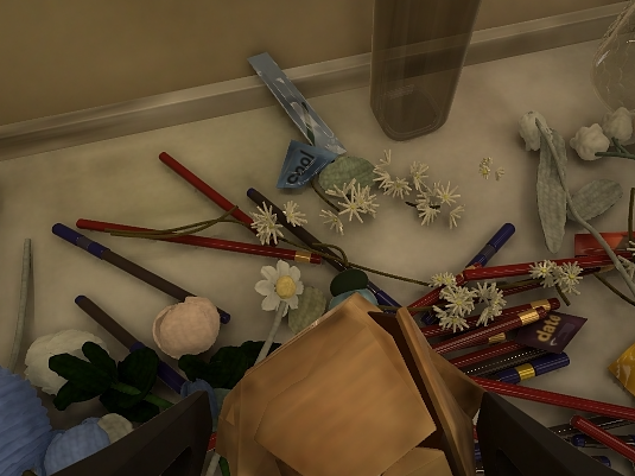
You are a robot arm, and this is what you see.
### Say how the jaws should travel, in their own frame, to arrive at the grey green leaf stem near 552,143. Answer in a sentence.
Using the gripper's own axes, the move from the fingertips to the grey green leaf stem near 552,143 is 148 mm to the right, 45 mm up and 230 mm forward.

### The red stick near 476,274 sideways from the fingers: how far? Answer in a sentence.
Lining my fingers up with the red stick near 476,274 takes a sideways move of 80 mm to the right.

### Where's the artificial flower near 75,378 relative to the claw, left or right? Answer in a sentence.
Compared with the jaws, the artificial flower near 75,378 is off to the left.

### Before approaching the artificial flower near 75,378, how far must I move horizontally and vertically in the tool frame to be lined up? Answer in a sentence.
To center the artificial flower near 75,378 on the tool axis, the gripper moves 151 mm to the left and 63 mm down.

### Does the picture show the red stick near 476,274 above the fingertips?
Yes.

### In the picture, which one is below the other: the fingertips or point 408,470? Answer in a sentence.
Point 408,470 appears below the fingertips in the picture.

